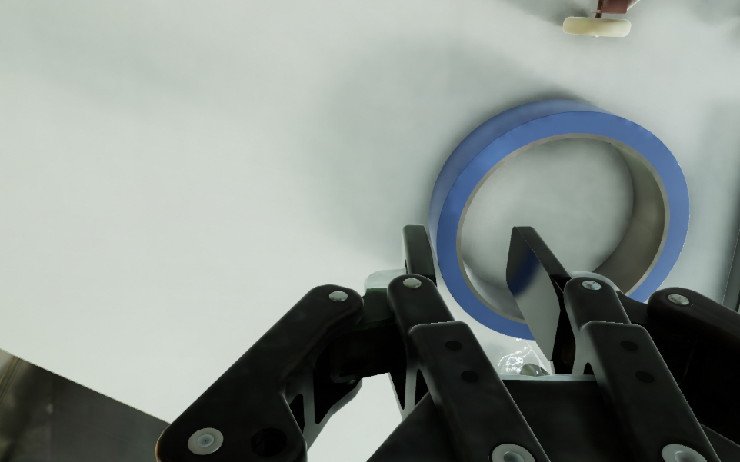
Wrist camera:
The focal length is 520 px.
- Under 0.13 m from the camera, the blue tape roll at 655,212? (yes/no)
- no
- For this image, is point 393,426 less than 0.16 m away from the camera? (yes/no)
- no
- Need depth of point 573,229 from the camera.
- 0.222 m
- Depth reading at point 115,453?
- 0.549 m
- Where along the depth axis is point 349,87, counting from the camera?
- 0.196 m
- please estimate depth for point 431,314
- 0.116 m
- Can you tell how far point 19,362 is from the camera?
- 0.501 m
